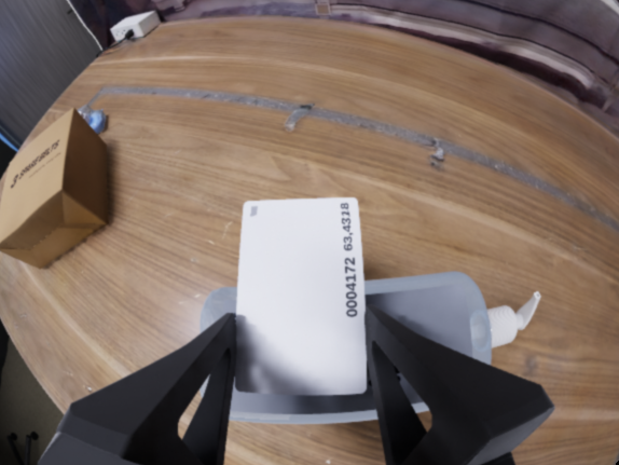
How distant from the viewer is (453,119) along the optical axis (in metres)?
0.300

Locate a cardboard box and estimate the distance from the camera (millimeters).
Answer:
(55, 192), 189 millimeters

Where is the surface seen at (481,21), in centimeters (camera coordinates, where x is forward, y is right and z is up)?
(29.3, 28.7, 33.8)

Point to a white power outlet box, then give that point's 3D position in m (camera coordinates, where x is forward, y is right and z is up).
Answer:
(150, 19), at (0.460, -0.392, 0.529)

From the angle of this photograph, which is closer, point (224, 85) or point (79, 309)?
point (79, 309)

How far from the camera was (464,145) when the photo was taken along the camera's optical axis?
0.929 ft

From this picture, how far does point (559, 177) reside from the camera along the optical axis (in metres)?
0.260

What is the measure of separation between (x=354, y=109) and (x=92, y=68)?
680 mm

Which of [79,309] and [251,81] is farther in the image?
[251,81]

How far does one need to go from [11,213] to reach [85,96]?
36.7 centimetres

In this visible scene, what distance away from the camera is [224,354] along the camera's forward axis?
0.312ft

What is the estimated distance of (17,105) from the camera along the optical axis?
0.810m

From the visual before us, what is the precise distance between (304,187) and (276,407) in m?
0.199

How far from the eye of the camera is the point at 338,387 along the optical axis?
9.9 cm

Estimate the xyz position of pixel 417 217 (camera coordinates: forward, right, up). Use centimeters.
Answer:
(25.2, 10.4, 1.4)

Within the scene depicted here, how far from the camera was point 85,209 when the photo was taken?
229 mm

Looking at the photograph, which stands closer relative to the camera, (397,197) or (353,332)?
(353,332)

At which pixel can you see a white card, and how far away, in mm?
(300,332), 108 mm

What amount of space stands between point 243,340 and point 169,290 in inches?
6.61

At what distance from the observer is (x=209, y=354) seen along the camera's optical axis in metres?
0.074
